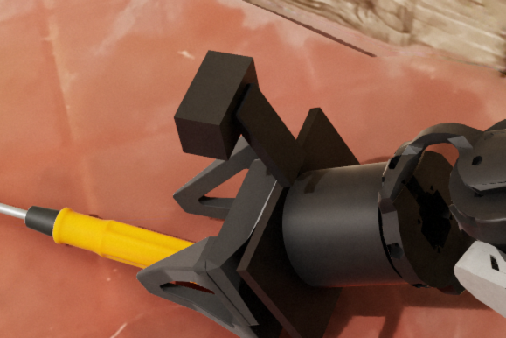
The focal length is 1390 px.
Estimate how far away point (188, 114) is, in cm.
61.0
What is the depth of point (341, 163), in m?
0.69
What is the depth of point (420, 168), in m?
0.62
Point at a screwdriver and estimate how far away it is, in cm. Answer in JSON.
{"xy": [67, 223], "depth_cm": 75.4}
